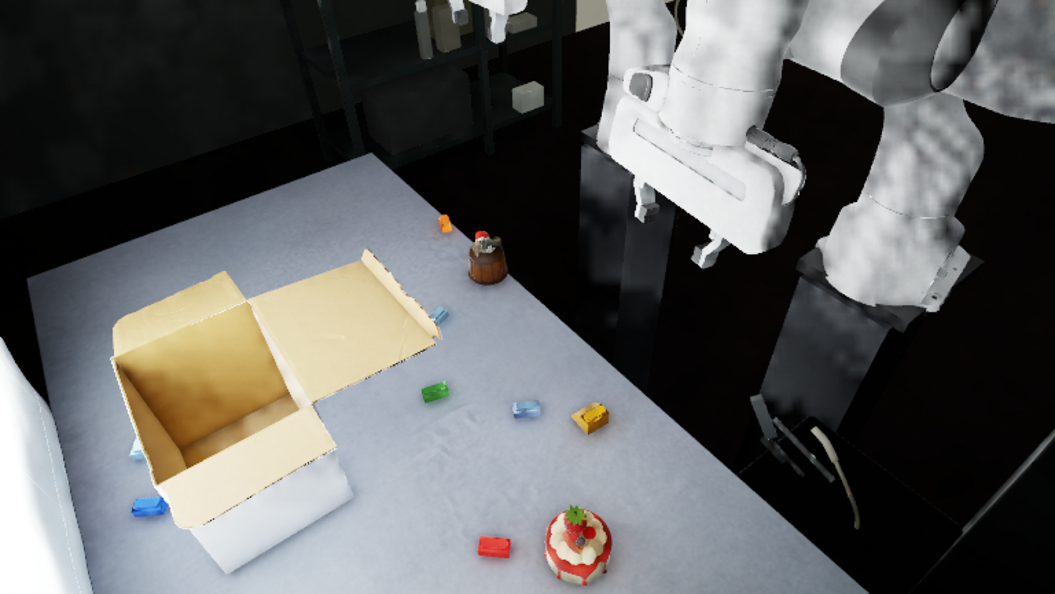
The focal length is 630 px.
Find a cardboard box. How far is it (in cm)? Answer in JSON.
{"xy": [301, 341], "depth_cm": 63.8}
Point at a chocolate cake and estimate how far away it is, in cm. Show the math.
Location: (484, 257)
Opposite edges: (488, 233), (488, 285)
Apparent span = 285 - 233 = 52 px
Real span ≈ 7.7 cm
Depth = focal length × real span / apparent span = 630 × 7.7 / 52 = 93.3 cm
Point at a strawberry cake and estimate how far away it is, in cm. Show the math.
Location: (583, 550)
Opposite edges: (570, 582), (585, 509)
Apparent span = √((585 - 570)² + (582 - 509)²) = 75 px
Real span ≈ 7.0 cm
Depth = focal length × real span / apparent span = 630 × 7.0 / 75 = 58.8 cm
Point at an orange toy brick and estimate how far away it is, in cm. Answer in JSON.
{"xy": [596, 418], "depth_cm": 73.7}
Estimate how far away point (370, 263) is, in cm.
73.5
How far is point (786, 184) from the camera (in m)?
0.495
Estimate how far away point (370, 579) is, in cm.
62.7
